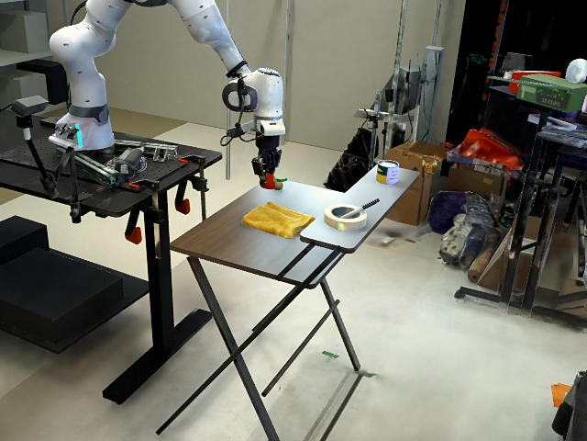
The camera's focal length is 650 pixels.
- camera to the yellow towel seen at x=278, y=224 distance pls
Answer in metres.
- ~1.93 m
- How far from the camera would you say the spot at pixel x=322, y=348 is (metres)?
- ~2.59 m
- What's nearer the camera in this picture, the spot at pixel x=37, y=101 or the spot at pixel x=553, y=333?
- the spot at pixel x=37, y=101
